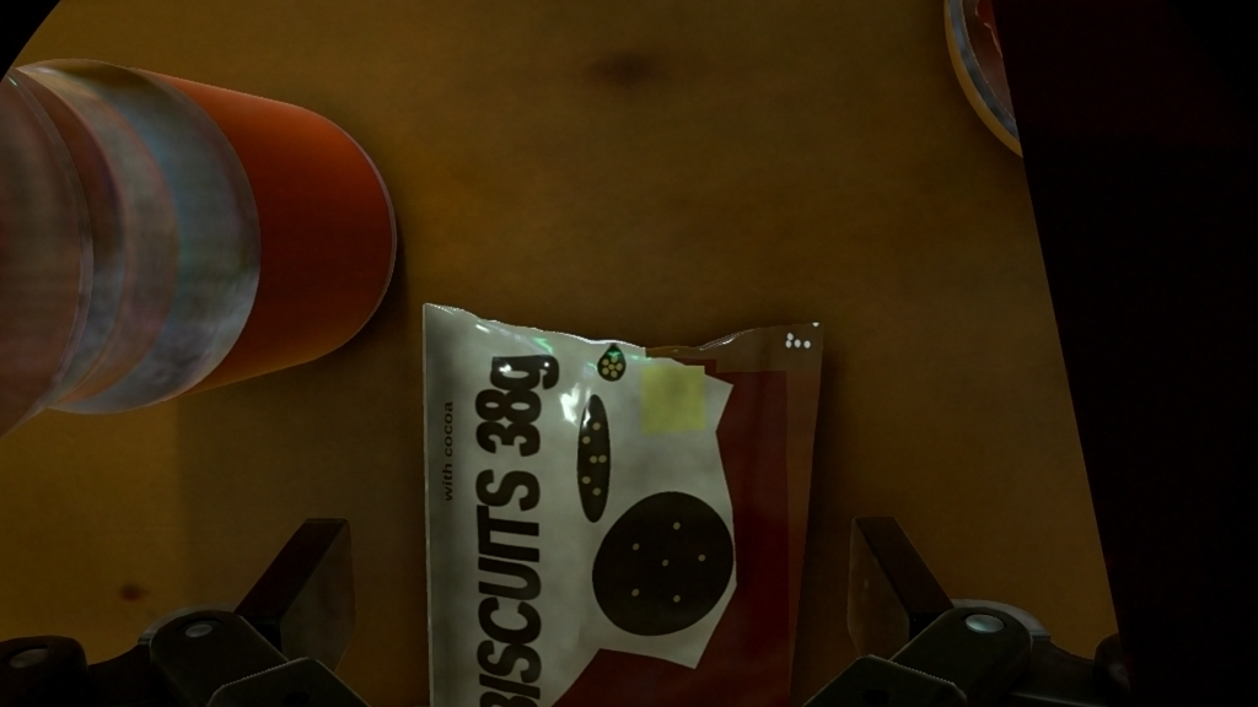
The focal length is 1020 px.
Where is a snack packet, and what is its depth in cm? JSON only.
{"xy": [619, 474], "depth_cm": 17.5}
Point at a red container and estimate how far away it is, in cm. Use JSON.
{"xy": [176, 281], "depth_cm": 14.0}
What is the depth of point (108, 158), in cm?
12.9
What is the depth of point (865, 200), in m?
0.194
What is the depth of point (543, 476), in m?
0.175
